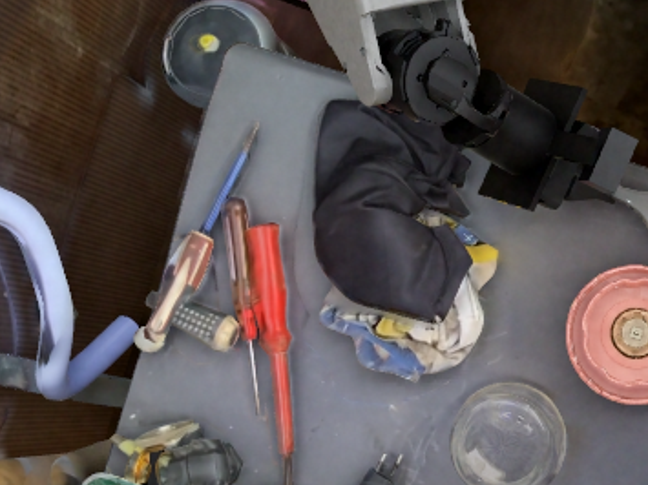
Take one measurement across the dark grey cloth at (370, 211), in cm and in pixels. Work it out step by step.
True size ≈ 13.1 cm
Endpoints: (312, 211), (469, 211)
Size in the image = 469 - 312 = 157 px
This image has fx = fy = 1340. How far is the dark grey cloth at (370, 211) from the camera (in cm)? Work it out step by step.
Distance = focal length * true size / size in the image = 1340 * 13.1 / 157 = 111.8 cm
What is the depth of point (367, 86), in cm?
93.9
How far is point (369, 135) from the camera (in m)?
1.12
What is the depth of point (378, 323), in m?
1.07
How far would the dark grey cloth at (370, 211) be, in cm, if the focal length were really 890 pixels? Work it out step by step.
Distance = focal length * true size / size in the image = 890 * 13.1 / 157 = 74.3 cm
